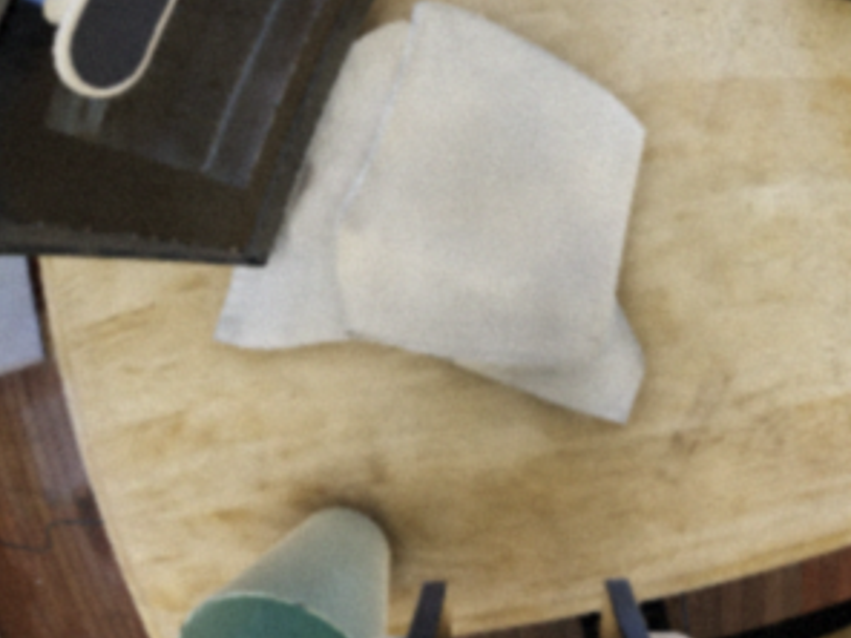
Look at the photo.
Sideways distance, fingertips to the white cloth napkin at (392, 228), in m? My estimate is 0.060 m left.
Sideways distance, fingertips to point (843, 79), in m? My estimate is 0.197 m right.
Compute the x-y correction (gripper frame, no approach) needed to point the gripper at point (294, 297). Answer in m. Shift 0.116 m left and 0.087 m up.
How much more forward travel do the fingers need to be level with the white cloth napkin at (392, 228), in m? Close to 0.126 m.
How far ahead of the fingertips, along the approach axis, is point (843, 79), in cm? 16.4 cm more.
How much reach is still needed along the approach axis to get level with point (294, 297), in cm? 14.4 cm more.
